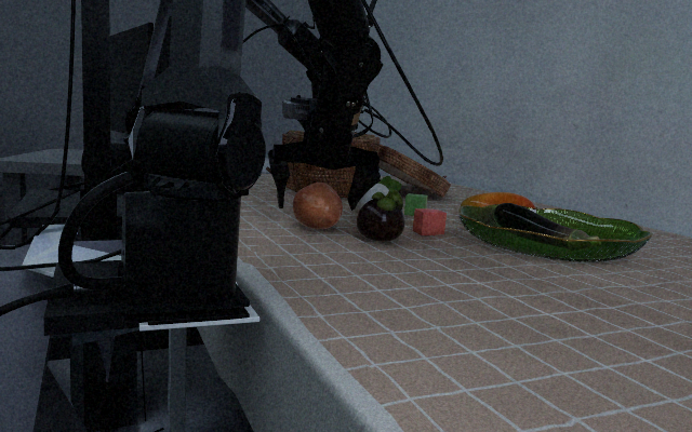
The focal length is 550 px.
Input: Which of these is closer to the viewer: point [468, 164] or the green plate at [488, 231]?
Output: the green plate at [488, 231]
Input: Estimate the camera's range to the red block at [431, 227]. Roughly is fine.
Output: 79 cm
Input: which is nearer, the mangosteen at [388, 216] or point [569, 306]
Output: point [569, 306]
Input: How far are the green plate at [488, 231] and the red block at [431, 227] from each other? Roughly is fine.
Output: 11 cm
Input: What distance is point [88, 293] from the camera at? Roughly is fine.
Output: 42 cm
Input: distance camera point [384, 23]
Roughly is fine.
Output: 195 cm
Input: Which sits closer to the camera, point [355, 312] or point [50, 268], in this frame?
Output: point [355, 312]
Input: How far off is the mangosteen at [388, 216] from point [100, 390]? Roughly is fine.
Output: 122 cm
